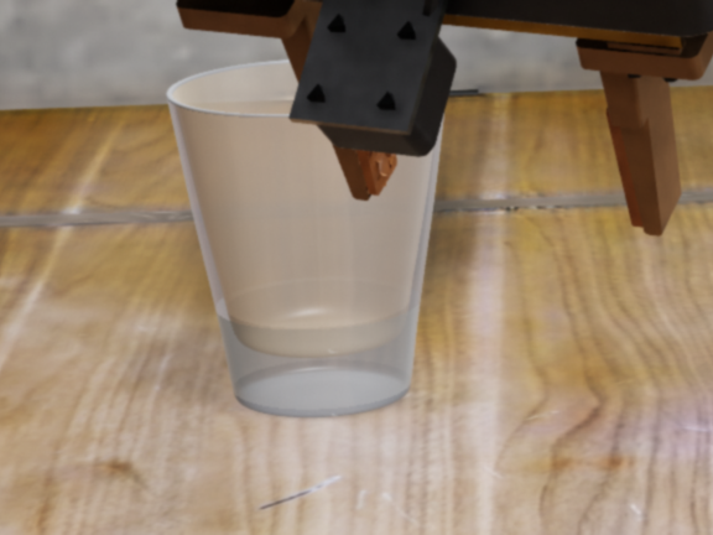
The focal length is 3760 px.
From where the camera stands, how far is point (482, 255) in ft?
4.72

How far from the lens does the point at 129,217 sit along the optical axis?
5.012ft

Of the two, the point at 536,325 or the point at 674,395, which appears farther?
the point at 536,325

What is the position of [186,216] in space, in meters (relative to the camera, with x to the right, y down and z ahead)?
(-0.069, -0.021, 1.525)

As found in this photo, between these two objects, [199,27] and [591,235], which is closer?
[199,27]

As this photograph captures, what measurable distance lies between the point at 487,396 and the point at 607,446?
0.234 feet

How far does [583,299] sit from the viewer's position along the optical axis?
1371 mm

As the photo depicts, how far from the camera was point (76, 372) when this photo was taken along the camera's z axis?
4.285 feet

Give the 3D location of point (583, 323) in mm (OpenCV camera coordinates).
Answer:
(81, 20, 1337)

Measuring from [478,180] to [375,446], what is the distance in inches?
14.72

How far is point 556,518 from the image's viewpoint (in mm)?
1125

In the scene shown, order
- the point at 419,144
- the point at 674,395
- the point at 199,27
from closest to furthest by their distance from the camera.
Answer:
the point at 419,144 → the point at 199,27 → the point at 674,395

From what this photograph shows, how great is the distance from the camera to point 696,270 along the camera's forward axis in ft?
4.60

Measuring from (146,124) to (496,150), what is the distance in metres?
0.18

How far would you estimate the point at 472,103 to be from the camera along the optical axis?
171.5 centimetres

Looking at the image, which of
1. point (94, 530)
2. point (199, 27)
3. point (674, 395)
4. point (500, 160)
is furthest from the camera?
point (500, 160)

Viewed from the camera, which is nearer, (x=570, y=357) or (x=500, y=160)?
(x=570, y=357)

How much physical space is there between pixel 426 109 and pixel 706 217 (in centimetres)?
71.9

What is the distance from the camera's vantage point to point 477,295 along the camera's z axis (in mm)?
1383

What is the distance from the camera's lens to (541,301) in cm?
137.0

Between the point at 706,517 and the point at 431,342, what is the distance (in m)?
0.22

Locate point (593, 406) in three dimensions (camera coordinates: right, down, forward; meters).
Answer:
(0.078, 0.046, 1.237)

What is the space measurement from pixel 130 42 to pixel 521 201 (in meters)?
0.29
